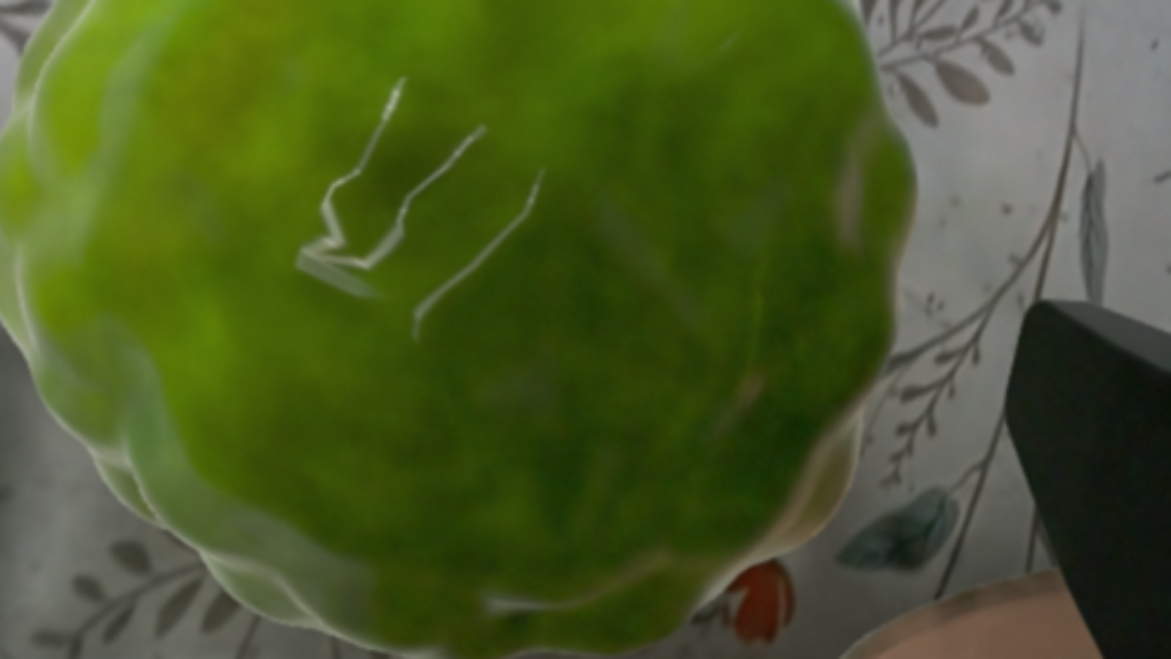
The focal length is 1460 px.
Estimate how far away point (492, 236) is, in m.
0.090
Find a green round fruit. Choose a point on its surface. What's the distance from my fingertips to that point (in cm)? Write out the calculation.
Where the fingertips would meet: pixel (453, 336), depth ≈ 11.1 cm
Green round fruit: pixel (389, 215), depth ≈ 9.1 cm
Ahead = object depth - fingertip depth = 9.1 - 11.1 = -2.0 cm
Right of the fingertips ≈ -0.5 cm
Down from the fingertips ≈ -1.0 cm
Total distance = √(ahead² + right² + down²) = √((-2.0)² + (-0.5)² + (-1.0)²) = 2.3 cm
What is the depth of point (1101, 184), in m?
0.226
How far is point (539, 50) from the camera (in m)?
0.094
